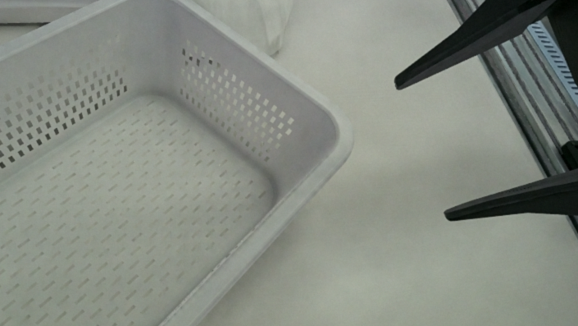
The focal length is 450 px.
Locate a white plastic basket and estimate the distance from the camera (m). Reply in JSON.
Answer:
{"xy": [147, 77], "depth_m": 0.488}

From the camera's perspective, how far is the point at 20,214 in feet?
1.300

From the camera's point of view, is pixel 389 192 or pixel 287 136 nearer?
pixel 287 136

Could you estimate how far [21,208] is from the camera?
0.400 m

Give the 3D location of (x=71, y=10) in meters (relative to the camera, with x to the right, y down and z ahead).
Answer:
(-0.250, -0.175, 0.517)

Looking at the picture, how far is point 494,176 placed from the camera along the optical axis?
54.6 centimetres

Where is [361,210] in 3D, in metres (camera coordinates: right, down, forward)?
(0.077, 0.051, 0.478)

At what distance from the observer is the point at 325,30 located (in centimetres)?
62.8

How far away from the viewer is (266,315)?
396 mm

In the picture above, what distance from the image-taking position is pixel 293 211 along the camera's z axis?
0.335 meters

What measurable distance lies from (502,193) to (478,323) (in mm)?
272

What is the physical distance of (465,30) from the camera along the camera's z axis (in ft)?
0.635

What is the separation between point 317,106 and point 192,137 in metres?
0.154

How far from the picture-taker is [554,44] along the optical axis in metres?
0.728

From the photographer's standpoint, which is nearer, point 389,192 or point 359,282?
point 359,282

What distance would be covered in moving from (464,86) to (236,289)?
0.428m

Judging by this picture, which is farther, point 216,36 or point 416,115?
point 416,115

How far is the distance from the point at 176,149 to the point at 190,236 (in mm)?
99
